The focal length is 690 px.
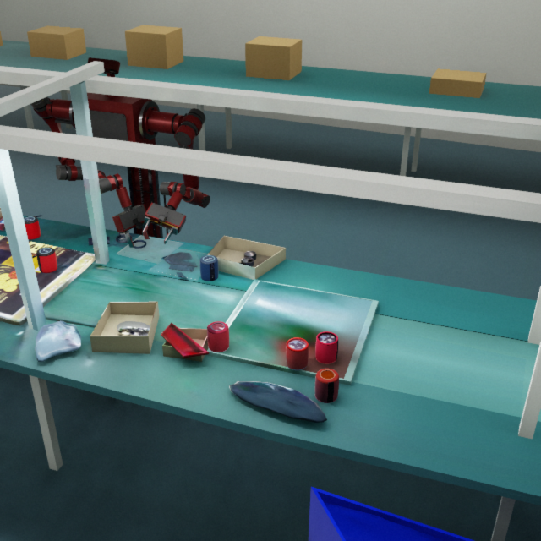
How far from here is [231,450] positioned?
3.080 metres

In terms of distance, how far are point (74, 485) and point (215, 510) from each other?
616 millimetres

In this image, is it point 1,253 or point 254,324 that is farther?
point 1,253

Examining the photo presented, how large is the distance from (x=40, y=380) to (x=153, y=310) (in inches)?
21.57

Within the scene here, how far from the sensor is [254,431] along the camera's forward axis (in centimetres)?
214.3

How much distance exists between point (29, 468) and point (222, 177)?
70.10 inches

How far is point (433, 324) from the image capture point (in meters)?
2.626

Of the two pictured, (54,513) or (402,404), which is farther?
(54,513)

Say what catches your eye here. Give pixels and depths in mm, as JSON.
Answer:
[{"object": "red cylinder", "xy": [325, 357], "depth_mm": 2362}, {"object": "grey metal post", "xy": [102, 243], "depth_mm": 2952}, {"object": "open cardboard box", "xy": [137, 336], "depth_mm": 2417}]

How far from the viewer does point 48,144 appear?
207.0 cm

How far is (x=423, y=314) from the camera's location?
8.802 ft

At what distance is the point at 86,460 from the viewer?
3.024 metres

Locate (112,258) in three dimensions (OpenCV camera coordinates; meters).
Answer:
(-0.698, -0.054, 3.053)

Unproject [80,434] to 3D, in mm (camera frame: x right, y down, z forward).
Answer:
(-869, 752, 3158)

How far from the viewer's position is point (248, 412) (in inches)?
86.46

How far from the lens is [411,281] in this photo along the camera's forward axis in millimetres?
2896

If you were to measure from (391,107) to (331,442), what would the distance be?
113.2 centimetres

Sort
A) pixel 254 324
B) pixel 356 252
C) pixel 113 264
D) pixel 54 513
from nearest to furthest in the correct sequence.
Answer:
pixel 254 324 → pixel 54 513 → pixel 113 264 → pixel 356 252
